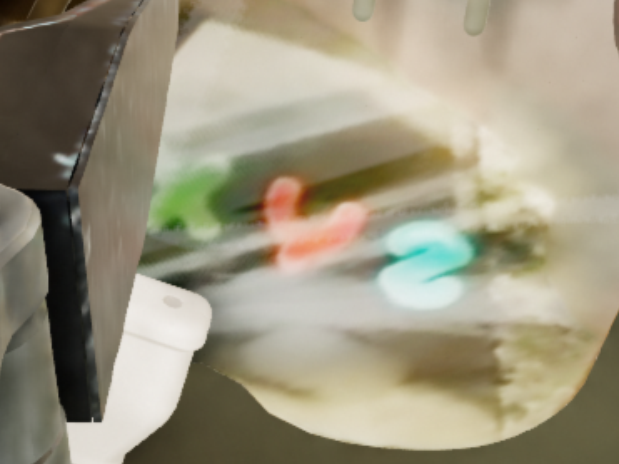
* **camera depth of the spot at pixel (316, 201):** 23.9 cm
* **the spot at pixel (261, 172) / the spot at pixel (264, 294) distance:** 2.8 cm
* **real distance the spot at pixel (431, 197) to the spot at pixel (272, 341):** 4.7 cm
